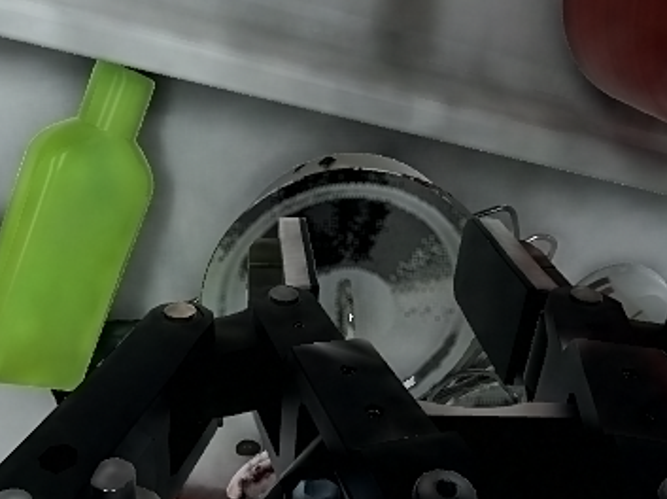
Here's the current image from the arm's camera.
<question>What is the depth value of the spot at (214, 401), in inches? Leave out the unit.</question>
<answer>4.6</answer>
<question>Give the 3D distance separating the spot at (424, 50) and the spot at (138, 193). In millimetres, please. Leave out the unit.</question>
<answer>106</answer>
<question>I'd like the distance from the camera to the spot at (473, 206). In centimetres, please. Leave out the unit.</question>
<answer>27.6</answer>
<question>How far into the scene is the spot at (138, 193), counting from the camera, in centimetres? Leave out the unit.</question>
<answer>23.0</answer>
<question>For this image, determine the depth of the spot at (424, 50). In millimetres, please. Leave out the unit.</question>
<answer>242</answer>
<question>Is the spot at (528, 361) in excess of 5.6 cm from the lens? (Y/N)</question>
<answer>Y</answer>
